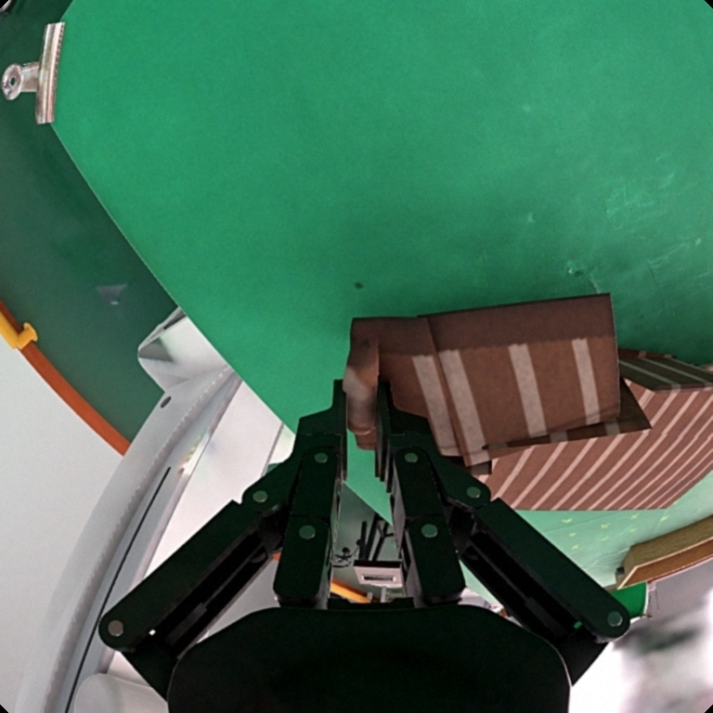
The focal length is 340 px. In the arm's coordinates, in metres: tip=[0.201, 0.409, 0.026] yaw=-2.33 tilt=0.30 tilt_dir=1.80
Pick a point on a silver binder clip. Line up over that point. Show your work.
Silver binder clip: at (50, 117)
Where the gripper would land: (379, 317)
Error right in the image ≈ -0.224 m
Error up in the image ≈ 0.152 m
Image right, in the arm's axes = (cos(yaw), sin(yaw)) = (cos(-2.33), sin(-2.33)) = (-0.688, -0.725)
Image up, in the arm's axes = (-sin(yaw), cos(yaw)) = (0.725, -0.688)
Move = error right × image right + error up × image up = -0.224 × (-0.688, -0.725) + 0.152 × (0.725, -0.688) = (0.264, 0.058) m
Goal = tip + move = (0.201, 0.409) + (0.264, 0.058) = (0.465, 0.467) m
Length of the move = √(0.264² + 0.058²) = 0.270 m
Lined up before the move (within 0.02 m)? 0.270 ≥ 0.02, so no
